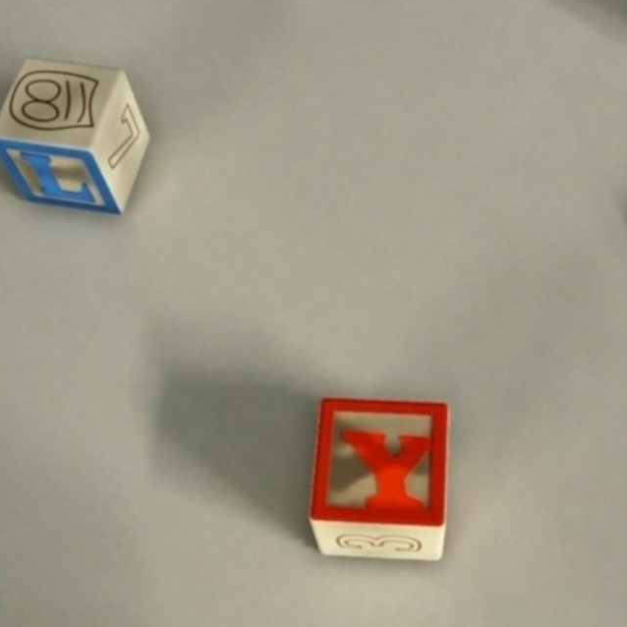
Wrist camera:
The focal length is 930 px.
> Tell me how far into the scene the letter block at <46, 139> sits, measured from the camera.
26 centimetres
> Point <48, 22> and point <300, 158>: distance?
10 centimetres
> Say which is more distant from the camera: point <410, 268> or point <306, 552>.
point <410, 268>
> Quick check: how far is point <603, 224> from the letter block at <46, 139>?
16 centimetres
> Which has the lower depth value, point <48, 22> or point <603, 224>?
point <603, 224>
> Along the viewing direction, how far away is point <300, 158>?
29 centimetres
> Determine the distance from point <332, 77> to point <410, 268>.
8 centimetres
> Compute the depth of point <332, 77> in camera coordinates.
30 centimetres
